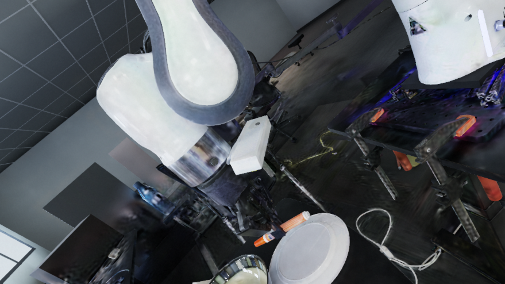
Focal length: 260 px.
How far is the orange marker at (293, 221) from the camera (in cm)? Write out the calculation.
Actual size ≈ 5.7 cm
Opposite edges: (283, 228), (309, 213)
Apparent size = √((309 − 283)² + (228 − 213)²) = 30 px
Depth = focal length × actual size / apparent size = 260 × 5.7 / 30 = 49.4 cm
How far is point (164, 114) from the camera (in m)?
0.331
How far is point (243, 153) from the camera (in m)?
0.343
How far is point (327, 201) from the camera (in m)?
1.790
